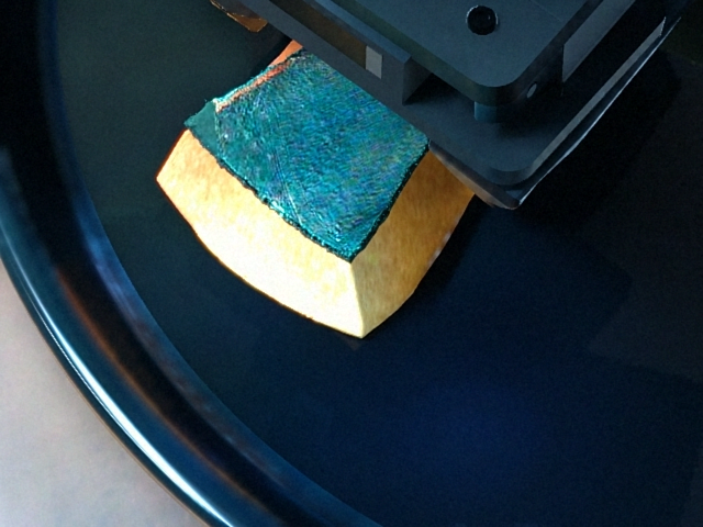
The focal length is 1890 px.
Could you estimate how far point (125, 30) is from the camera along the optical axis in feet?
1.47

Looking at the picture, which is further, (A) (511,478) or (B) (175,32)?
(B) (175,32)

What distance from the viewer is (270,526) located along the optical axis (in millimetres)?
378

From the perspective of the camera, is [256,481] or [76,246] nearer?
[256,481]

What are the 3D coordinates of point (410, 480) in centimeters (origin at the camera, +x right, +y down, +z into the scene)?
(1.3, 4.6, 40.3)

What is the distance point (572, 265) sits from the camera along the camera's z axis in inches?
16.61

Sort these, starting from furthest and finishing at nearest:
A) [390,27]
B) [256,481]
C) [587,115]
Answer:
[256,481], [587,115], [390,27]

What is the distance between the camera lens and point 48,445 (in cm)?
41.1

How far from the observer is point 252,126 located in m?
0.41

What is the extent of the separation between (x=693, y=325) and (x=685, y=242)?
0.02 m

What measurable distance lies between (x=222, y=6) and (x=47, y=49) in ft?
0.19

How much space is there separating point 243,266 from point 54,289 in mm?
45

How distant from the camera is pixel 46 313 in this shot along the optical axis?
39.7 centimetres

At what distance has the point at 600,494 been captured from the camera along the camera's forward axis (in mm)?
401

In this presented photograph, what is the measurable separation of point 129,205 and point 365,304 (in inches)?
2.44

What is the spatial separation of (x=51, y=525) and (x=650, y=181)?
0.15m

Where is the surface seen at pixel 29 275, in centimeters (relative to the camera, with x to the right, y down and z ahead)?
(-6.8, 0.2, 40.0)

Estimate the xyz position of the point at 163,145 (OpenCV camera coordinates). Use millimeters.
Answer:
(-43, -27, 436)

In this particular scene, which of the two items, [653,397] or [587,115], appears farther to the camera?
[653,397]

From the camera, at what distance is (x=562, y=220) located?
426 mm

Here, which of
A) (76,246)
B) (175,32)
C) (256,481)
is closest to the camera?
(256,481)

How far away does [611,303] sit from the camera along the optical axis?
0.42 meters

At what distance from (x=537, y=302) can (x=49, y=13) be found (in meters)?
0.14
